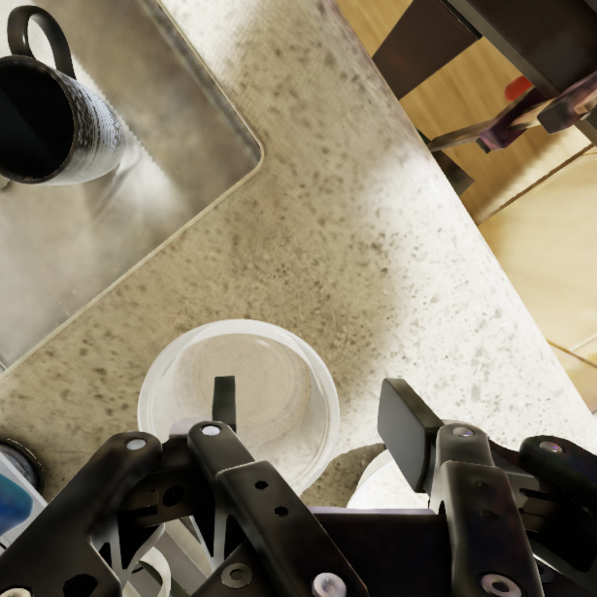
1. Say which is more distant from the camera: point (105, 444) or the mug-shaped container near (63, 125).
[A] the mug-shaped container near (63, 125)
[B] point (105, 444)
A
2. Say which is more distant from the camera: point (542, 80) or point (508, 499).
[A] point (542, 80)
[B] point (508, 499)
A
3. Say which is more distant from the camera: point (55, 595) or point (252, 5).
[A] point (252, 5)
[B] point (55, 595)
A
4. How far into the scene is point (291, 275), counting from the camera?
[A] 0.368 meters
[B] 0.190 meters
A
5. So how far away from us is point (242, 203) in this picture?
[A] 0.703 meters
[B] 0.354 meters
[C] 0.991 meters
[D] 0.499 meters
B
